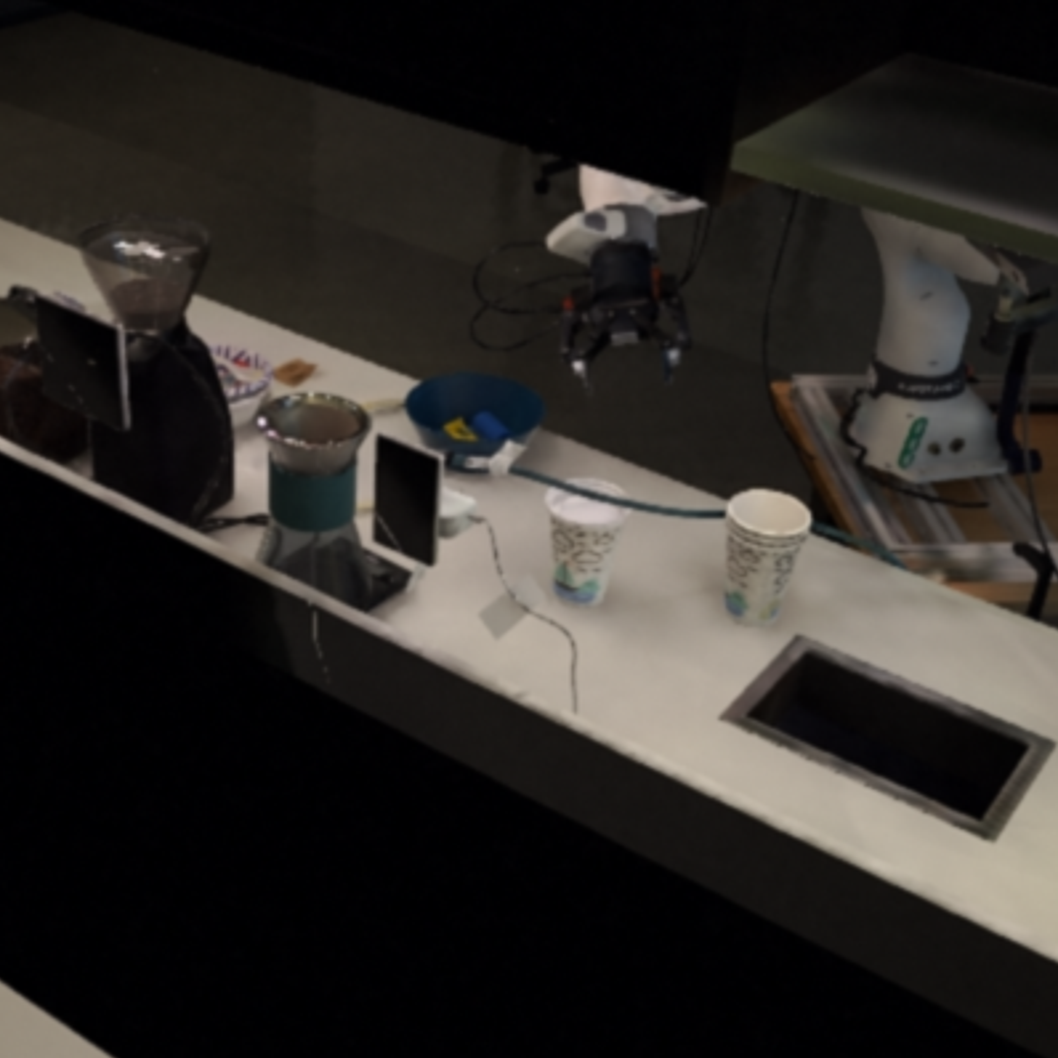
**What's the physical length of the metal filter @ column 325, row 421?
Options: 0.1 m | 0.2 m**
0.1 m

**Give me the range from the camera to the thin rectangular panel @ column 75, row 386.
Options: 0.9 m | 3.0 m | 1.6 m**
1.6 m

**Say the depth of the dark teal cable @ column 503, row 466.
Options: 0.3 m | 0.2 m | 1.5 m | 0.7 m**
1.5 m

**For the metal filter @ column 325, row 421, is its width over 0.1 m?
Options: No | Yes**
No

